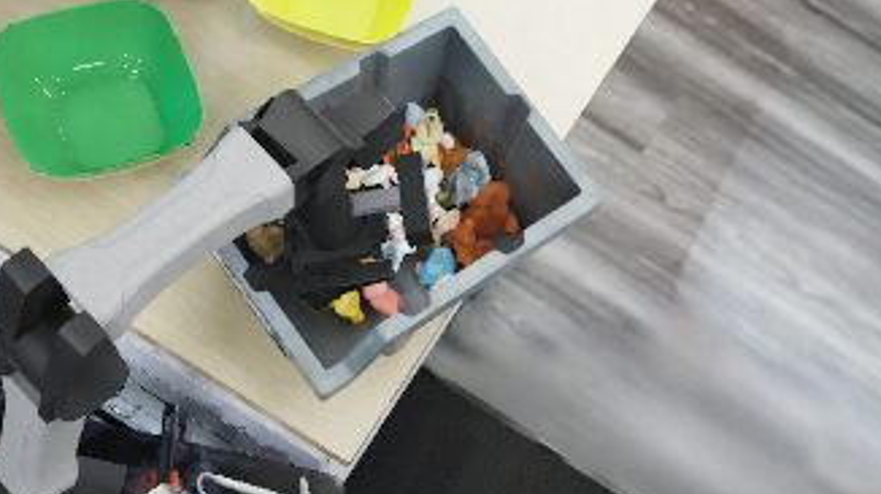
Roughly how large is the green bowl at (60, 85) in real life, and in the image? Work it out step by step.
True size ≈ 20.0 cm
Edges: (3, 119), (185, 59)
Size in the image = √((185 - 3)² + (119 - 59)²) = 192 px
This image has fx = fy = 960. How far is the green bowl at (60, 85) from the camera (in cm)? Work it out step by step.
Distance = focal length × true size / size in the image = 960 × 20.0 / 192 = 100.0 cm
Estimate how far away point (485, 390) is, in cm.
202.7
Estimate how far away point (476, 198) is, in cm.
111.3
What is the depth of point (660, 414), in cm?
209.2
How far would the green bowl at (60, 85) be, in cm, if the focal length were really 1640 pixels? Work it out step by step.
Distance = focal length × true size / size in the image = 1640 × 20.0 / 192 = 170.8 cm
